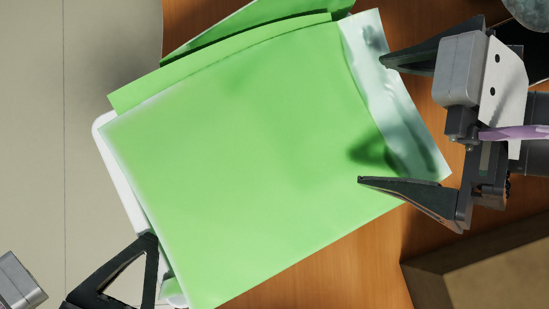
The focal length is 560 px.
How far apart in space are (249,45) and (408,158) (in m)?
0.163

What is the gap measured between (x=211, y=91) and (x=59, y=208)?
965 millimetres

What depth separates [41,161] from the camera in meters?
1.274

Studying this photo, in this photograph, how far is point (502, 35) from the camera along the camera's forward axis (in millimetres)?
607

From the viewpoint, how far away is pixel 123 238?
127.8 centimetres

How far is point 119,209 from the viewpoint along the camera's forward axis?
1.283 meters

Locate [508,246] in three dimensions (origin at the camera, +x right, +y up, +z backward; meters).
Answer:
(0.205, -0.081, -0.488)

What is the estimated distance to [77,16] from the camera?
131.7 centimetres

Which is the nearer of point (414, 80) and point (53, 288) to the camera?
point (414, 80)

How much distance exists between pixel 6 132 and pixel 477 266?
3.707 feet

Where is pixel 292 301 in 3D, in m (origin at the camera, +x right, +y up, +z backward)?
(0.018, -0.149, -0.565)

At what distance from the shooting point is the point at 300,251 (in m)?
0.442

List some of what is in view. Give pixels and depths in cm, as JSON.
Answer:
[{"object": "green mailer bag", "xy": [233, 177], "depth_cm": 42.9}]

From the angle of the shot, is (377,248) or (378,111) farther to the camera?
(377,248)

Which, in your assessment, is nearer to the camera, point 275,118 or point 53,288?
point 275,118

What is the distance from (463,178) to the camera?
1.165 ft

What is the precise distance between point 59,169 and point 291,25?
980 mm

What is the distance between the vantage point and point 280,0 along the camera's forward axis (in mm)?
431
